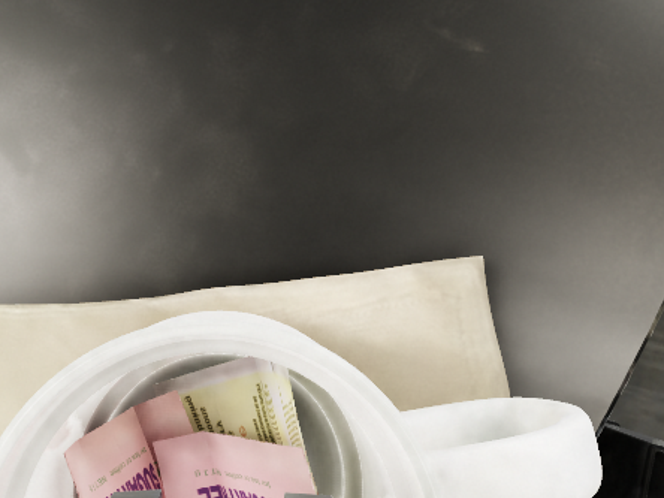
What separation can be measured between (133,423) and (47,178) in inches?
3.21

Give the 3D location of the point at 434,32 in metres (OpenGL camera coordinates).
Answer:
(0.032, 0.067, -0.307)

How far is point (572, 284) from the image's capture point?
12.12 inches

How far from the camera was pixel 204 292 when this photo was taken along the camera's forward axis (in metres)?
0.287

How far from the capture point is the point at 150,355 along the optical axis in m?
0.195

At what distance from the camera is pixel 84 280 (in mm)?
296

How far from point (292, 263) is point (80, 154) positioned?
2.86 inches

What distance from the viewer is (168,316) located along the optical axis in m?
0.286

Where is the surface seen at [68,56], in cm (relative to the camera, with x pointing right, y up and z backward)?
(-8.2, 5.9, -29.7)

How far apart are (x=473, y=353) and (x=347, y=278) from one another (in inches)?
1.68

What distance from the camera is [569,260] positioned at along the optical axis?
0.308 m

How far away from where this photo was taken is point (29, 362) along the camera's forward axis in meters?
0.288

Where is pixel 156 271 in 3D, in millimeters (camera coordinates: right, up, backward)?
(-53, -7, -298)

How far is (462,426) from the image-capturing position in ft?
0.849

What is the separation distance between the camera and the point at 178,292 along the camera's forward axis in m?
0.298
